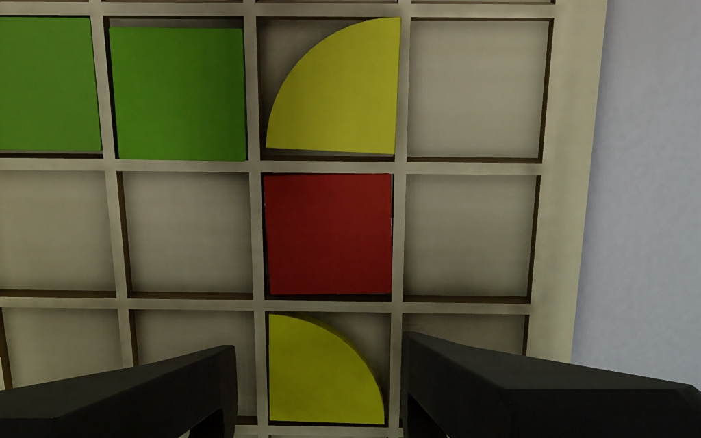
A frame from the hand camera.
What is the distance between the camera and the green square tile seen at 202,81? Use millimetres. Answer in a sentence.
The depth of the green square tile seen at 202,81 is 127 millimetres.
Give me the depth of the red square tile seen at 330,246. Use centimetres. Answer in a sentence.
The distance between the lens and the red square tile seen at 330,246 is 13.5 centimetres.
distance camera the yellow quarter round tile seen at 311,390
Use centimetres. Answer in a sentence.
The depth of the yellow quarter round tile seen at 311,390 is 14.4 centimetres.
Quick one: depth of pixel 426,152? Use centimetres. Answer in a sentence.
Relative to the camera, pixel 426,152 sits at a depth of 13.3 centimetres.
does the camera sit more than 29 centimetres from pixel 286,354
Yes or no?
no
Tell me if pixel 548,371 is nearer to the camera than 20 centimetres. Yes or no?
yes
